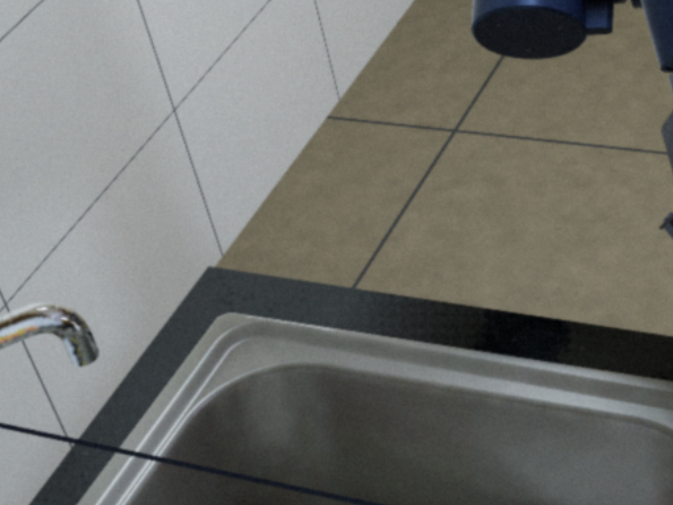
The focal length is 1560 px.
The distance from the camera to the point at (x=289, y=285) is 1.19 meters.
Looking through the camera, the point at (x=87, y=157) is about 2.23 meters away.
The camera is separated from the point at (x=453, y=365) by 1.09 meters.
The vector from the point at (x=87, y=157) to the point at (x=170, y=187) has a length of 0.22 meters.
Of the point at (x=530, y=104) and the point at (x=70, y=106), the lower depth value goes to the point at (x=70, y=106).
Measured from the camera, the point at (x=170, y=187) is 2.42 meters away.
